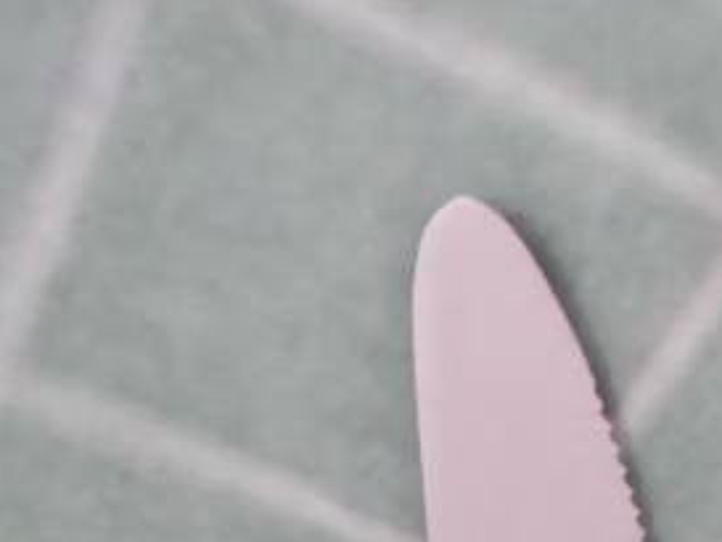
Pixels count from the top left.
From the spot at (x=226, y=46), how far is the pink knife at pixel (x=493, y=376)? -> 31mm
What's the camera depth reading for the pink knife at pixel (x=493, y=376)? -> 92mm
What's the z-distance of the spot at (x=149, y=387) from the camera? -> 101mm
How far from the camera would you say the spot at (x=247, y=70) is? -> 88mm
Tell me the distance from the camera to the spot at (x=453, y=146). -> 88mm
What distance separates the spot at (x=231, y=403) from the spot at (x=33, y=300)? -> 17mm
